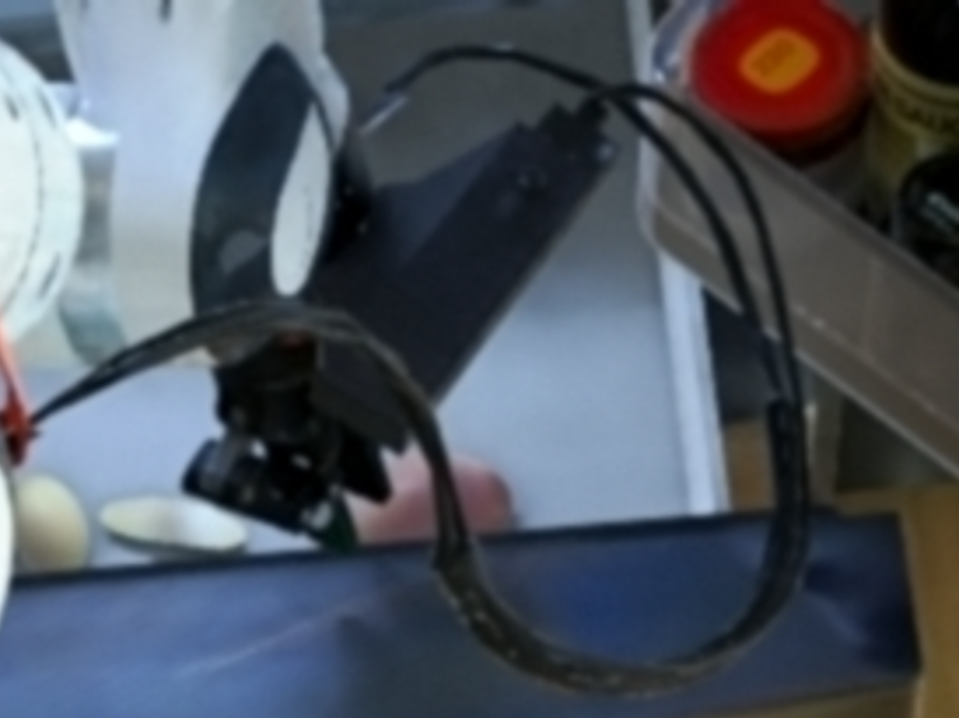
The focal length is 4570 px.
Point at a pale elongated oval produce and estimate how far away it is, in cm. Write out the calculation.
Pixel: (194, 520)
Opposite edges: (101, 512), (244, 530)
Size in the image = √((244 − 101)² + (530 − 512)²) = 144 px
Physical size ≈ 6.5 cm
Distance = focal length × physical size ÷ size in the image = 4570 × 6.5 ÷ 144 = 206.3 cm
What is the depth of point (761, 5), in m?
1.725
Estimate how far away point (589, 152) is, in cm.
164.2
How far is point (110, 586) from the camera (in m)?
1.831
